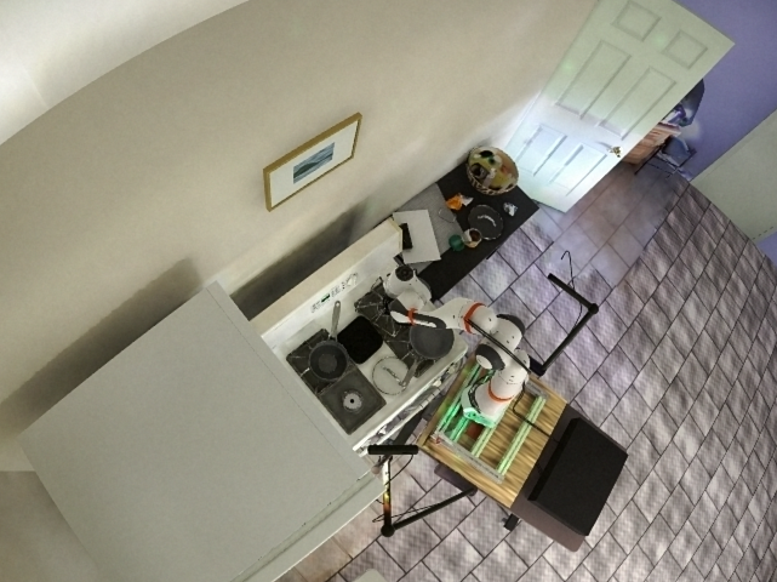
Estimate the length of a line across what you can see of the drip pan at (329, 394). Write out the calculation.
Physical span ≈ 22.3 cm
Edges: (332, 416), (371, 384)
Span in pixels = √((371 - 332)² + (416 - 384)²) = 50 px
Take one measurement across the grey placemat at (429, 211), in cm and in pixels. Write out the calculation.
Physical span ≈ 30.3 cm
Edges: (414, 195), (453, 235)
Span in pixels = √((453 - 414)² + (235 - 195)²) = 56 px
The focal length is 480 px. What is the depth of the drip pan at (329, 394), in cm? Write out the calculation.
Distance = focal length × physical span / span in pixels = 480 × 22.3 / 50 = 214.1 cm
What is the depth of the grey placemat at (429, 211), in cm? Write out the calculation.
Distance = focal length × physical span / span in pixels = 480 × 30.3 / 56 = 259.7 cm
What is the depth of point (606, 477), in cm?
209.3
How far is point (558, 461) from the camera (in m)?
2.099
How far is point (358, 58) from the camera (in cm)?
112.1
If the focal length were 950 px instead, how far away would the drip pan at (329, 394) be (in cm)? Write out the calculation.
Distance = focal length × physical span / span in pixels = 950 × 22.3 / 50 = 423.7 cm
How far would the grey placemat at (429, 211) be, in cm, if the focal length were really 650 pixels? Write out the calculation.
Distance = focal length × physical span / span in pixels = 650 × 30.3 / 56 = 351.7 cm
